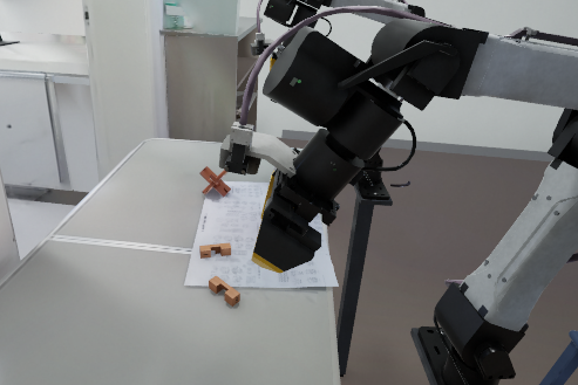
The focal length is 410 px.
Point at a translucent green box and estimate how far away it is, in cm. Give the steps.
Location: (188, 5)
Edge pixels: (163, 10), (238, 15)
Span in the image = sqrt((238 - 163)**2 + (15 - 10)**2) = 75 px
Actual span ~ 30.3 cm
Depth = focal length * actual span / span in the image = 410 * 30.3 / 75 = 165.6 cm
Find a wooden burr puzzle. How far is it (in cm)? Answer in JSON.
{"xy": [205, 172], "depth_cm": 105.3}
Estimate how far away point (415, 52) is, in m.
0.319
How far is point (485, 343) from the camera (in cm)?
47.1
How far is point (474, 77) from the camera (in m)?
0.350
